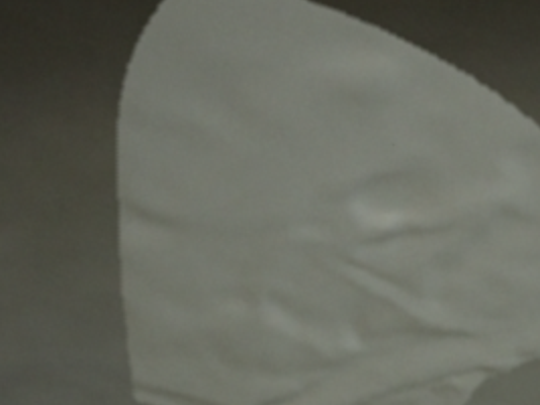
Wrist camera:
How far off is pixel (472,163) from whoever took this picture? Reply in plain English.
Looks like 31.6cm.
Can you tell how far pixel (496,90) is from the camera? Reply in plain English.
Its depth is about 32.7cm.
What depth would a depth sensor at the camera report for pixel (340,237)? Reply in plain English.
Looks like 30.9cm.
Say the depth of pixel (354,379). Reply in plain English.
29.0cm from the camera.
Given 20cm, is pixel (245,124) nearer the camera than that? Write 1 for yes and 0 for no.
0
Judge whether pixel (486,154) lies more than 70cm away from the camera. Write 1 for yes and 0 for no.
0
What distance separates pixel (486,154) from pixel (496,90)? Reply in plain English.
approx 1.6cm
